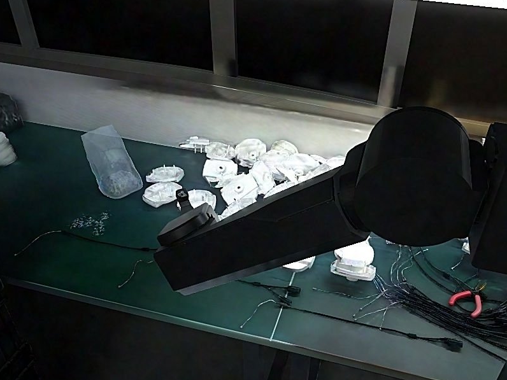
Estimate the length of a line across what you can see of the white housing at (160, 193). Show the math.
Real span ≈ 12.1 cm
Edge pixels: (143, 200), (181, 185)
Span in the image = √((181 − 143)² + (200 − 185)²) = 41 px
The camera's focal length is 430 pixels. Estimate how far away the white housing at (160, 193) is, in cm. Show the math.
Depth = focal length × real span ÷ span in the image = 430 × 12.1 ÷ 41 = 126.9 cm
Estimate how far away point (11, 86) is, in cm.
167.5
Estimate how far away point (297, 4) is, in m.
1.37
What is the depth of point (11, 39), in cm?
169.6
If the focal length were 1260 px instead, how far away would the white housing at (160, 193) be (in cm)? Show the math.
Depth = focal length × real span ÷ span in the image = 1260 × 12.1 ÷ 41 = 371.9 cm
